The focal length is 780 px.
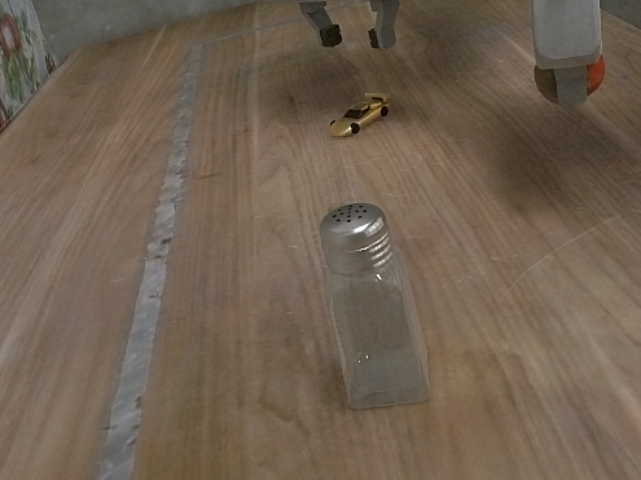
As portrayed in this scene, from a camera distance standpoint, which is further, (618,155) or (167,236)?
(167,236)

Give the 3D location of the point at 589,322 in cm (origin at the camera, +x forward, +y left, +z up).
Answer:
(40.9, -13.8, -4.2)

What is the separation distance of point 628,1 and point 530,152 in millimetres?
989

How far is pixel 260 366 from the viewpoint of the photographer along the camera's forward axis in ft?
1.441

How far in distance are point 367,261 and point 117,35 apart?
1.171 metres

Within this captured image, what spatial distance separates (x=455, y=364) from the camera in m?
0.404

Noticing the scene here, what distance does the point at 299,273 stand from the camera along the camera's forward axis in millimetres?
519

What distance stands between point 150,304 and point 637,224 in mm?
314

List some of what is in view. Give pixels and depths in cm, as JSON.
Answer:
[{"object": "toy car", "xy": [351, 122], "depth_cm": 71.2}, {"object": "clear glass shaker", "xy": [381, 331], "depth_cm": 36.6}]

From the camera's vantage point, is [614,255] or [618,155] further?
[618,155]

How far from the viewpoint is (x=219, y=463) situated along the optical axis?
0.379 metres

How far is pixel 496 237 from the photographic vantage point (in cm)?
50.2

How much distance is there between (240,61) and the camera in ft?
3.410

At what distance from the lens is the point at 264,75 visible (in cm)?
95.1

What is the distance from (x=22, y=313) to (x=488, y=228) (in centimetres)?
33.3

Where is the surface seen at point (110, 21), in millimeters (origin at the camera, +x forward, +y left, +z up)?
(1379, 375, 391)

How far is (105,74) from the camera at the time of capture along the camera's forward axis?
1.162 meters

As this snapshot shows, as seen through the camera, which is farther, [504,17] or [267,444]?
[504,17]
